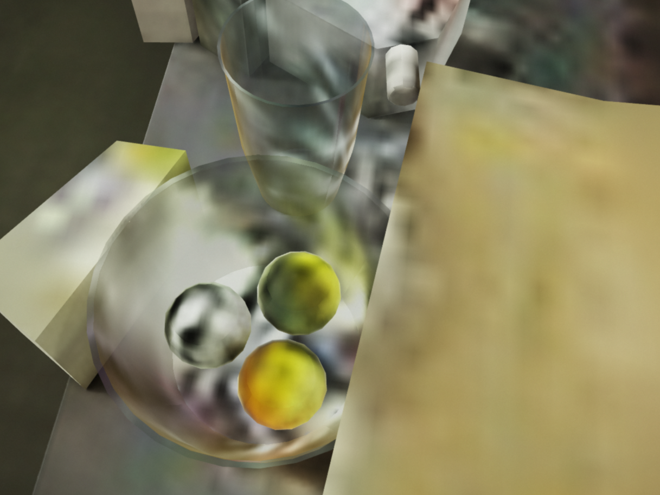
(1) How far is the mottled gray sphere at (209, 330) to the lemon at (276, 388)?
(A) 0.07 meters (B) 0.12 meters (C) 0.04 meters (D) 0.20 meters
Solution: C
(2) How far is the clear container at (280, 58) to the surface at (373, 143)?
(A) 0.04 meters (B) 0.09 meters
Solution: B
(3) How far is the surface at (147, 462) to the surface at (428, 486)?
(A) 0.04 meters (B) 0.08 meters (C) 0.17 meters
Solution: C
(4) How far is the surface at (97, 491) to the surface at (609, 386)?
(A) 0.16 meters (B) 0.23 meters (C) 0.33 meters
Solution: B
